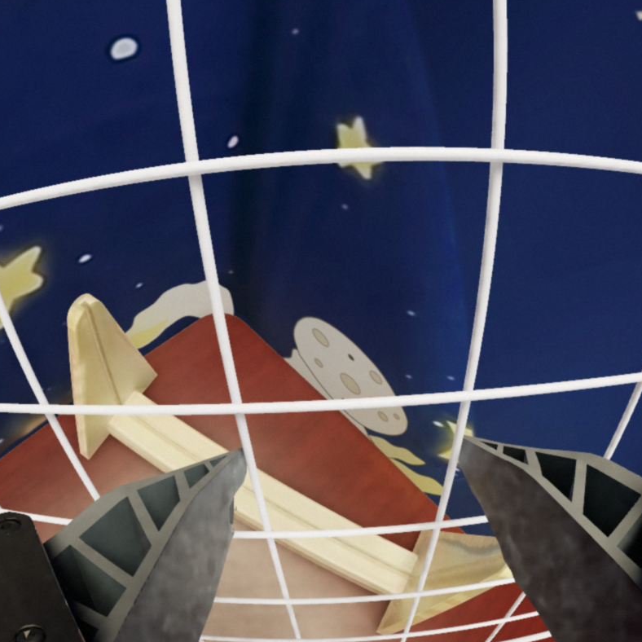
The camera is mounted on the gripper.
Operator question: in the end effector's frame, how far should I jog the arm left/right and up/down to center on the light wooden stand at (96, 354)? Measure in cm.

left 19.1 / down 3.7

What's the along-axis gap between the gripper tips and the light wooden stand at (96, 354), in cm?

22.6

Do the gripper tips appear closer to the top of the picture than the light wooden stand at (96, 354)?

no

